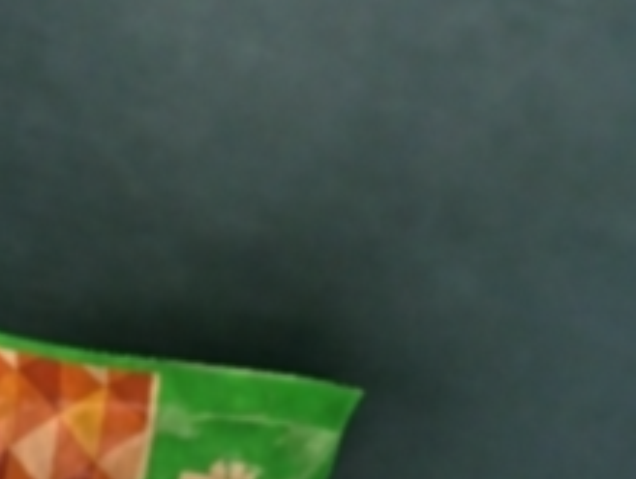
Which one is closer to the lens, the spot at pixel <469, 384> or the spot at pixel <425, 13>, in this image? Use a full sentence.
Out of the spot at pixel <469, 384> and the spot at pixel <425, 13>, closest to the camera is the spot at pixel <425, 13>.
How far off is the spot at pixel <210, 103> from whoever took this picture? Use a full sentence.
The camera sees the spot at pixel <210, 103> at a depth of 0.219 meters.
How far back from the lens is the spot at pixel <515, 204>? Use a full sentence.
From where the picture was taken, the spot at pixel <515, 204> is about 0.219 meters away.
